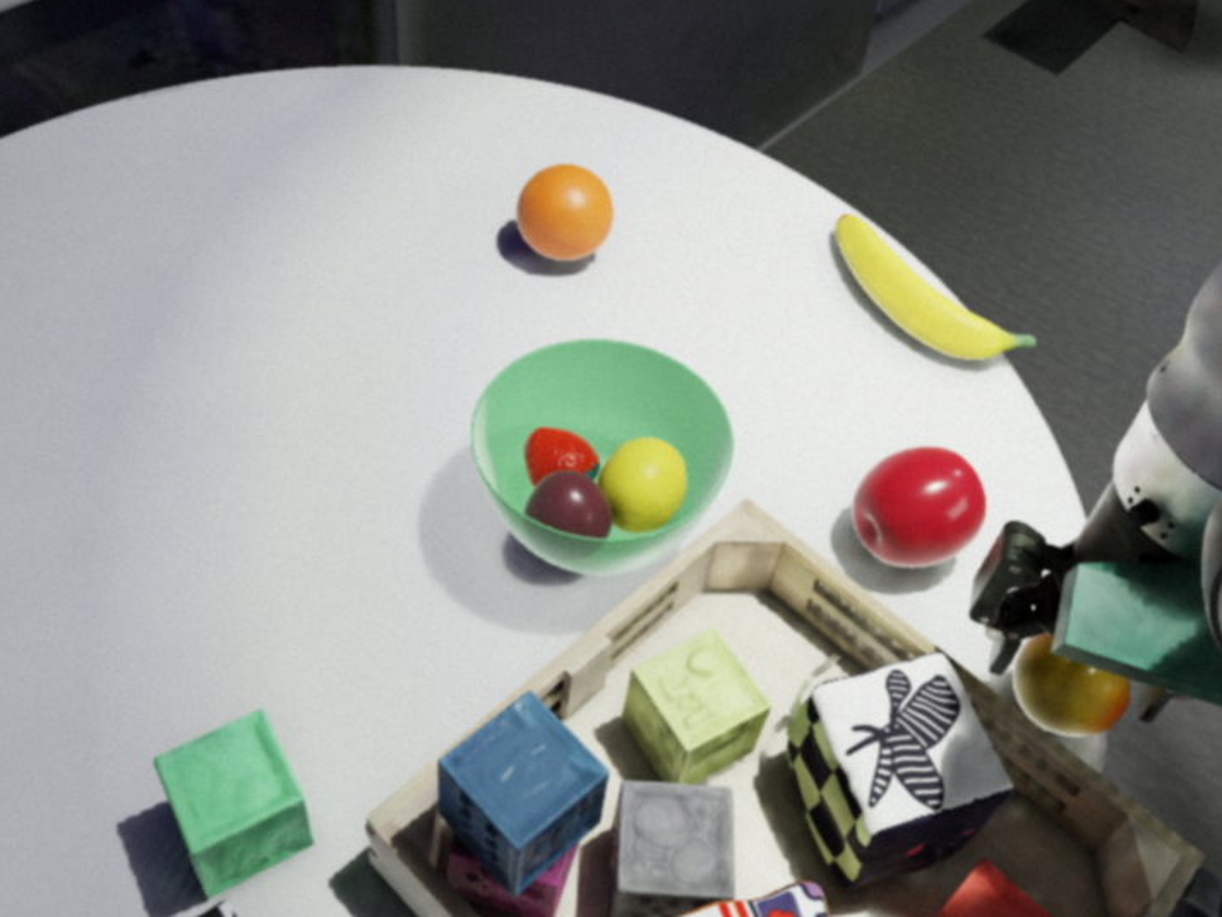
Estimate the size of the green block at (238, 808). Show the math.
Real size ≈ 7.4 cm
Edge pixels: (204, 734), (266, 868)
Size in the image = √((266 - 204)² + (868 - 734)²) = 148 px
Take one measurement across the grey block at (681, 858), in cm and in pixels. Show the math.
Real size ≈ 6.1 cm
Edge pixels: (610, 855), (733, 861)
Size in the image = √((733 - 610)² + (861 - 855)²) = 123 px
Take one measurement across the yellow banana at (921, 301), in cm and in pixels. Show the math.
Real size ≈ 15.1 cm
Edge pixels: (838, 244), (997, 353)
Size in the image = √((997 - 838)² + (353 - 244)²) = 193 px
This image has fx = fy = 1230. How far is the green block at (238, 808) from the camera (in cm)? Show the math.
Distance from the camera = focal length · real size / size in the image = 1230 · 7.4 / 148 = 61.5 cm
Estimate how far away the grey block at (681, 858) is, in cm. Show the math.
Distance from the camera = focal length · real size / size in the image = 1230 · 6.1 / 123 = 61.0 cm
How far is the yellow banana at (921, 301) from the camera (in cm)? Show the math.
Distance from the camera = focal length · real size / size in the image = 1230 · 15.1 / 193 = 96.2 cm
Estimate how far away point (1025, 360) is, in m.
2.468
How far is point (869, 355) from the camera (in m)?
0.899
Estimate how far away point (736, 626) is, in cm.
72.6
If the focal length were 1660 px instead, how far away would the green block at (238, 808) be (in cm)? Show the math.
Distance from the camera = focal length · real size / size in the image = 1660 · 7.4 / 148 = 83.0 cm
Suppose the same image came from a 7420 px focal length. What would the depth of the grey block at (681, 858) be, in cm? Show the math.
Distance from the camera = focal length · real size / size in the image = 7420 · 6.1 / 123 = 368.0 cm
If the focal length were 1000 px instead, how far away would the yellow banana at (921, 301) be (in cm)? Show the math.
Distance from the camera = focal length · real size / size in the image = 1000 · 15.1 / 193 = 78.2 cm
